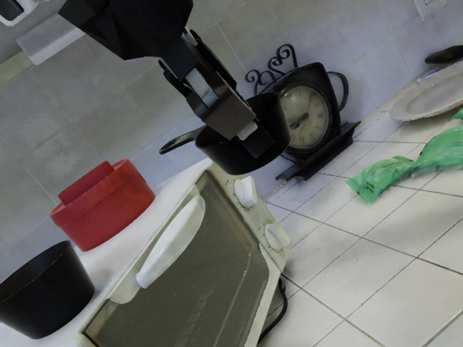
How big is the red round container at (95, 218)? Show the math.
True span: about 11.7 cm
Edges: (63, 231), (141, 175)
Apparent span = sqrt((141 - 63)^2 + (231 - 175)^2) = 96 px
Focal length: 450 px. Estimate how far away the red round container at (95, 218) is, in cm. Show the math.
Distance = focal length * true span / apparent span = 450 * 11.7 / 96 = 54.8 cm
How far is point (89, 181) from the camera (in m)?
0.556
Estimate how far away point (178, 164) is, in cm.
89.1
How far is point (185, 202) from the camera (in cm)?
49.2
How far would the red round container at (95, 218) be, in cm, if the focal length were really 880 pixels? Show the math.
Distance = focal length * true span / apparent span = 880 * 11.7 / 96 = 107.2 cm
